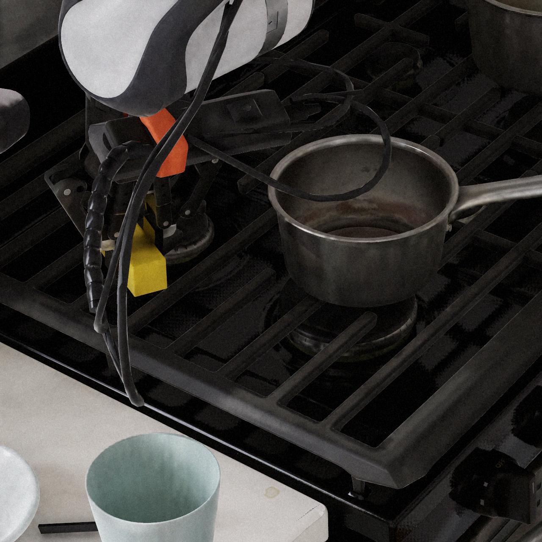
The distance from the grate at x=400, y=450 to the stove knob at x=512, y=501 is 0.5 ft.
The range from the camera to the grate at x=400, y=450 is 4.6 ft.
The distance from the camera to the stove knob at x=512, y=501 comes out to 5.0 ft.
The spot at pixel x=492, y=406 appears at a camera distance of 5.0 ft.
